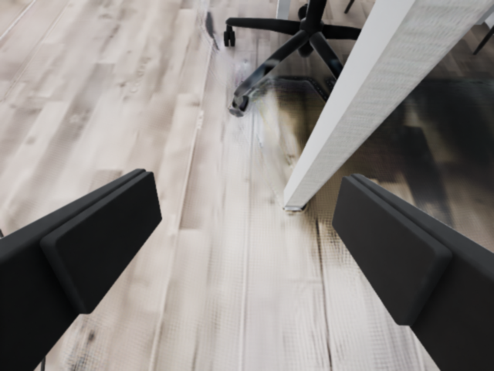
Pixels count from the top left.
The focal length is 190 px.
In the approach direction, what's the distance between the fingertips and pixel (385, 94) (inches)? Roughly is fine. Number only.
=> 6
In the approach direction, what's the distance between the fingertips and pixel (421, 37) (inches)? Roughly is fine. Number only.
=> 4
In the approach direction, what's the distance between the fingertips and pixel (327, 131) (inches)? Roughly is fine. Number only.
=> 8
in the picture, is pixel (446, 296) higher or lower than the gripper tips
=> lower
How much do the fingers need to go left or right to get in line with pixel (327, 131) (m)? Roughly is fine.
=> right by 0.11
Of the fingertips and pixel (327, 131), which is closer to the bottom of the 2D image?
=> the fingertips
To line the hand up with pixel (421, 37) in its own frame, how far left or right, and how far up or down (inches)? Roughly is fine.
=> right by 5; up by 3
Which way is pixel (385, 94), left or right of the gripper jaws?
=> right
